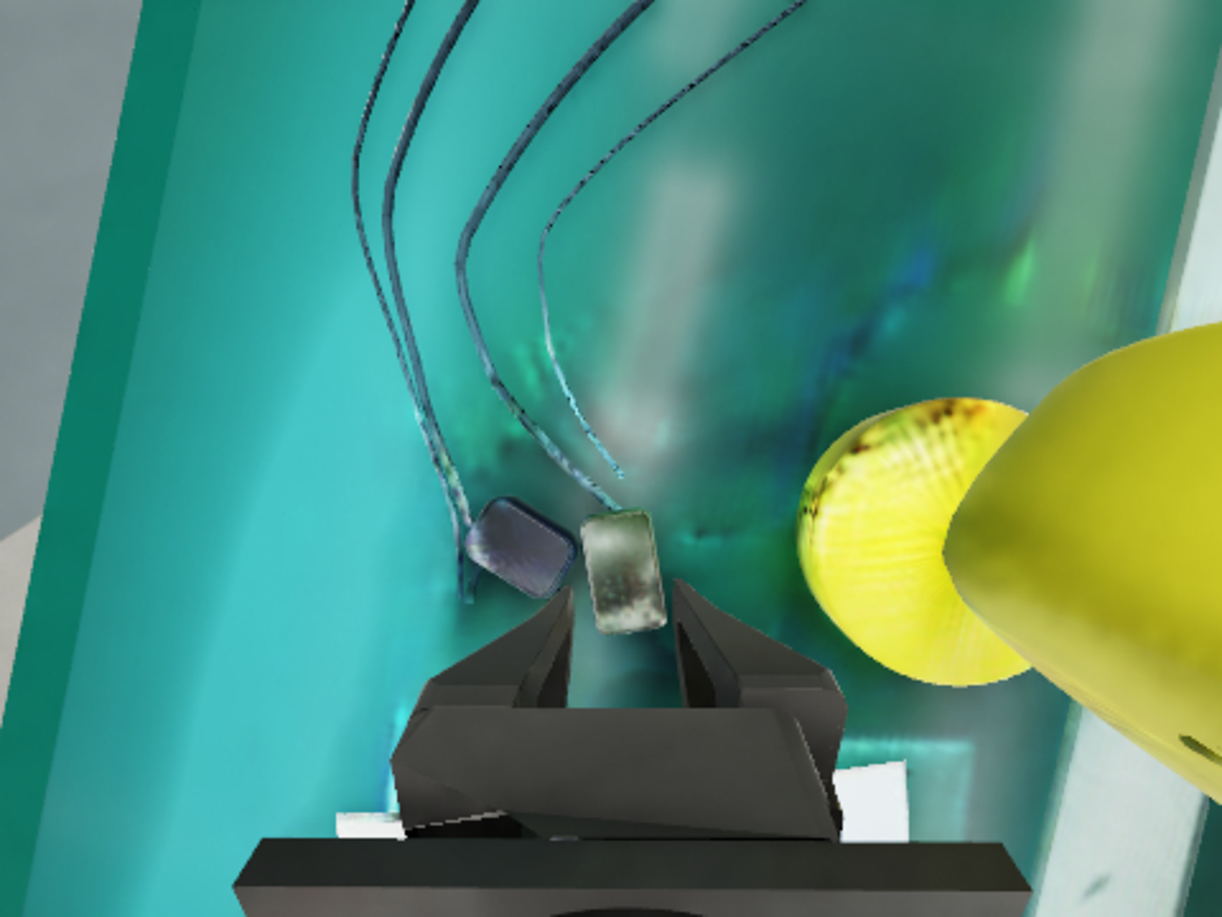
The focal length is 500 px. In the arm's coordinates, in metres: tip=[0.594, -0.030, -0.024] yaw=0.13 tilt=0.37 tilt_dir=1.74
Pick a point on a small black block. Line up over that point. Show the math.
Small black block: pixel (543, 556)
Going straight down, the gripper lands at: (623, 593)
Error right in the picture ~ -0.029 m
Error up in the picture ~ 0.013 m
Picture right, in the arm's axes = (cos(yaw), sin(yaw)) = (cos(0.13), sin(0.13)) = (0.992, 0.130)
Picture up, in the arm's axes = (-sin(yaw), cos(yaw)) = (-0.130, 0.992)
Move = error right * picture right + error up * picture up = -0.029 * (0.992, 0.130) + 0.013 * (-0.130, 0.992) = (-0.030, 0.009) m
New position = tip + move = (0.594, -0.030) + (-0.030, 0.009) = (0.564, -0.021) m
Length of the move = sqrt((-0.030)**2 + 0.009**2) = 0.031 m
Lined up already (within 0.02 m)? 0.031 >= 0.02, so no
